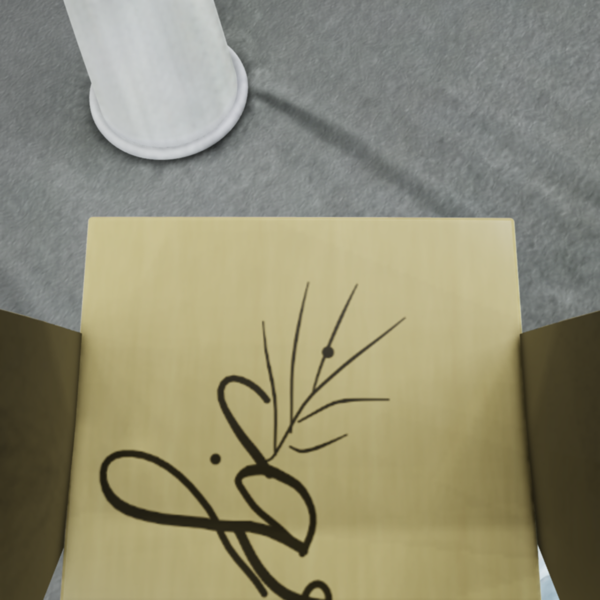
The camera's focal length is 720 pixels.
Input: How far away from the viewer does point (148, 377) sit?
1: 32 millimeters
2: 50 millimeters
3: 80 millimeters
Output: 3
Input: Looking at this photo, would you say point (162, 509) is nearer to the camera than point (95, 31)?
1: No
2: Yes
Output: 2
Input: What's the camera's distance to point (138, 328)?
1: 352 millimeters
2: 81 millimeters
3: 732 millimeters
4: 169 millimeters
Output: 2
